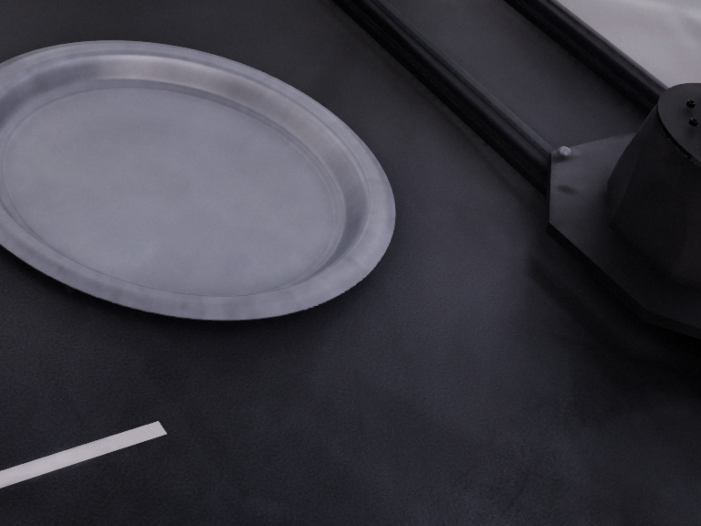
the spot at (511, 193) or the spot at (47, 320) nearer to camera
spot at (47, 320)
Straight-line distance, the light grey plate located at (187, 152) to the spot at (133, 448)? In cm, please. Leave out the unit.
24.2
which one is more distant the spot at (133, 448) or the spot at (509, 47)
spot at (509, 47)
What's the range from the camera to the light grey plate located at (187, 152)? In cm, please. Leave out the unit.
74.8
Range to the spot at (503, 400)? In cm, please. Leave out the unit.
65.8
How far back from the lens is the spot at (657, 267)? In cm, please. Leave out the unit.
73.8
